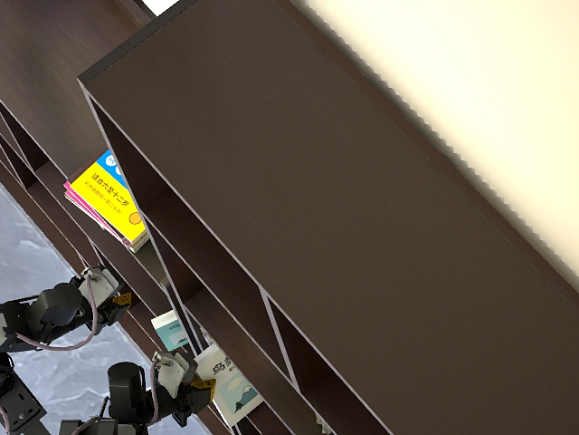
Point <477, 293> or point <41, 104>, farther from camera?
point <41, 104>
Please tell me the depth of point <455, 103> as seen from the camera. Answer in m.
2.28 m
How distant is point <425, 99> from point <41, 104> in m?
1.24 m
